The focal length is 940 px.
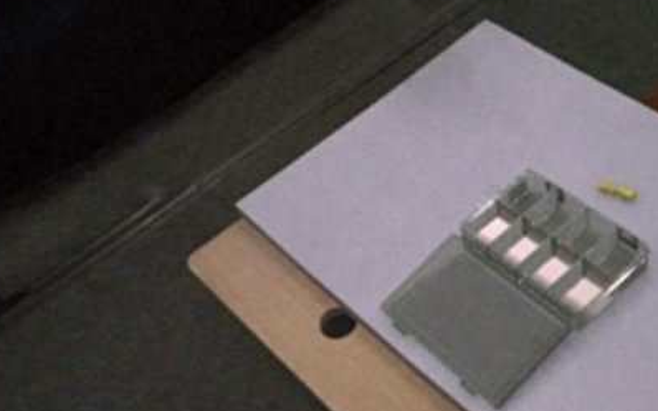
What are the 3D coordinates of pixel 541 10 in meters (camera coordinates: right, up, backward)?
(0.561, 0.514, -2.444)

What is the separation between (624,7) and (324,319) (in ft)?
5.089

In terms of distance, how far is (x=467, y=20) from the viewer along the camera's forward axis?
2481mm

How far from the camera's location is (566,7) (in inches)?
95.74

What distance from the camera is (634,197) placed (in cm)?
117.7

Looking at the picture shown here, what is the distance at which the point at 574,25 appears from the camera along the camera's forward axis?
2378mm

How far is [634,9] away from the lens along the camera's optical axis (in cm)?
237.2

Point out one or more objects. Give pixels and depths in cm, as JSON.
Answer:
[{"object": "compartment box", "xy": [491, 350], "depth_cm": 107.0}]

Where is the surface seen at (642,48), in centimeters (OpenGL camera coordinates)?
(77.1, 38.6, -227.0)

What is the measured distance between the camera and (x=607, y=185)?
3.909ft

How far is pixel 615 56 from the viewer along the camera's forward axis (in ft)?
7.449

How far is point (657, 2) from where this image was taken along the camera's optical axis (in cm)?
236.9
